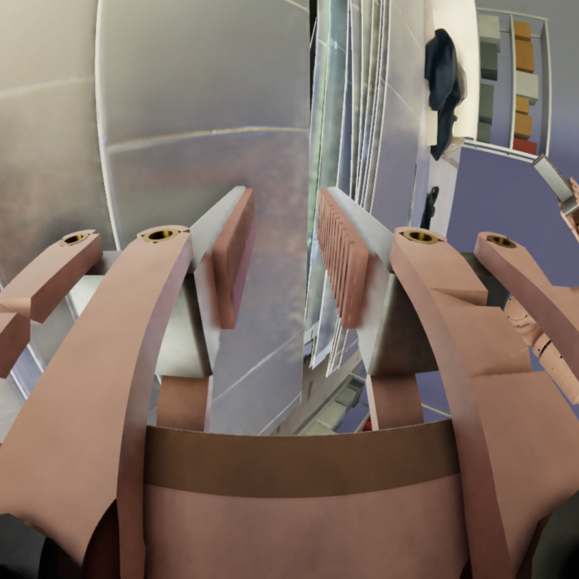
Q: Figure out the depth difference between the black rag located at (443, 64) and the closer point (141, 227)
Tell me briefly.
A: The black rag located at (443, 64) is farther by 154 mm.
Q: Let me know the depth of the grey sheet located at (411, 63). Tell me briefly.
A: Depth: 161 mm.
Q: Need depth of point (336, 192) from the camera. Tell me briefly.
A: Its depth is about 93 mm.
